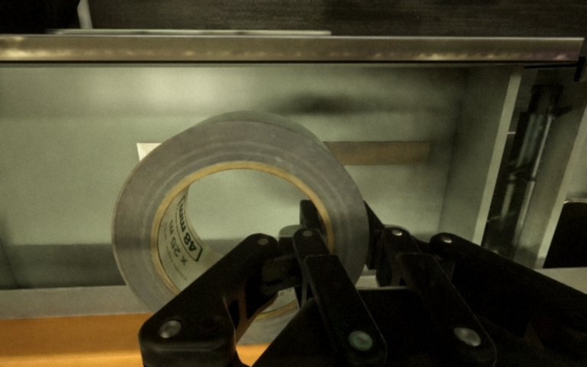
[INFO] depth excess of the flat strip at (342, 148) over the grey tape roll at (237, 141) (inches): 8
[INFO] depth difference (the surface at (537, 116) farther than the surface at (410, 282)) (inches): 8
[INFO] the surface at (346, 241) depth estimate (inches): 5
[INFO] the surface at (492, 276) camera depth (inches): 4
[INFO] camera-to-surface at (235, 16) distance (inches): 38
